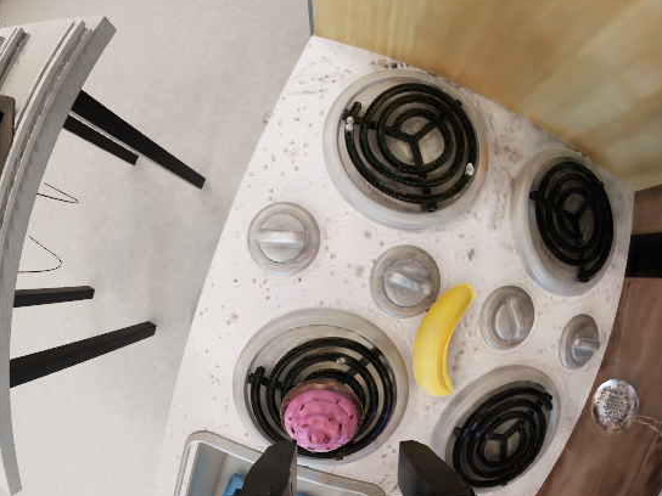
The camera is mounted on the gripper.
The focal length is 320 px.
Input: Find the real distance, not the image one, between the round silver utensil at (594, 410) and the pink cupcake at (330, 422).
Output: 25.4 cm
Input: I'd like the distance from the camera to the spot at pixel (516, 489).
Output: 21.8 cm
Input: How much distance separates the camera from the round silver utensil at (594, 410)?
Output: 19.4 cm
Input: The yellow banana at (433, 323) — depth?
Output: 20.4 cm
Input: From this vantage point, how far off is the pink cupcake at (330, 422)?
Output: 15.8 cm
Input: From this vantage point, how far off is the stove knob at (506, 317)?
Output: 21.6 cm
